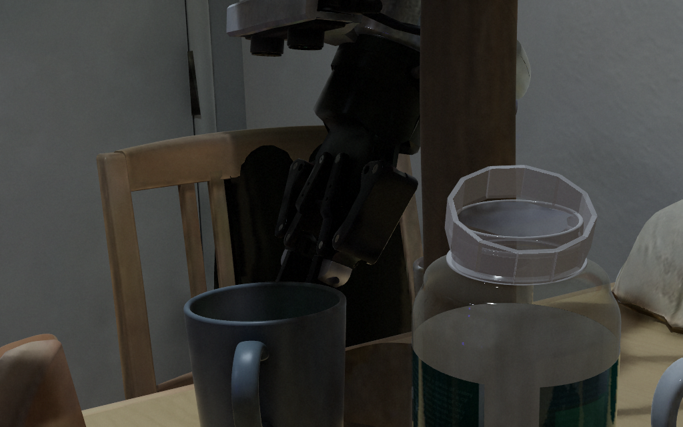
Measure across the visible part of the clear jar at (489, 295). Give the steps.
Real size ≈ 7.2 cm
Opposite edges: (416, 295), (613, 295)
Apparent size = 613 - 416 = 197 px
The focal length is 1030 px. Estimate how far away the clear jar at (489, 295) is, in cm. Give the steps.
Distance = focal length · real size / apparent size = 1030 · 7.2 / 197 = 37.6 cm
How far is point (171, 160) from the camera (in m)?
1.382
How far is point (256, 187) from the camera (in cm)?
146.1
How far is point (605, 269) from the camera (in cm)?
143.1
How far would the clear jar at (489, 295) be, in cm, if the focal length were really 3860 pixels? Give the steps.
Distance = focal length · real size / apparent size = 3860 · 7.2 / 197 = 141.1 cm
